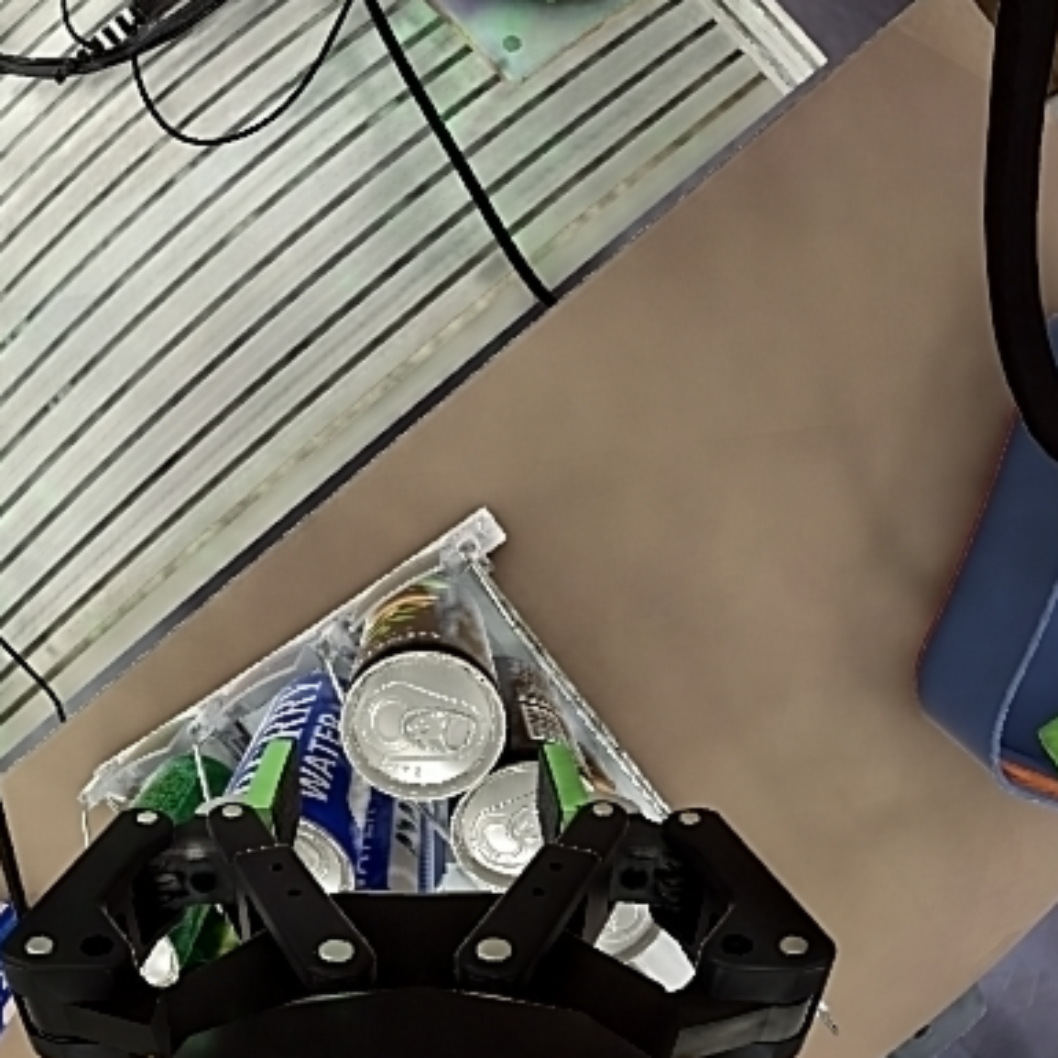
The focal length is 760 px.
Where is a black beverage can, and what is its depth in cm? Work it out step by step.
Position in the image: (399, 726)
Endpoints: (346, 687), (499, 687)
Size in the image = 499 - 346 = 153 px
Real size ≈ 4.6 cm
Distance = focal length · real size / size in the image = 760 · 4.6 / 153 = 22.8 cm
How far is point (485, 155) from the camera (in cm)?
47.9
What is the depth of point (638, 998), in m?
0.090
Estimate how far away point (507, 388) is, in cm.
34.5
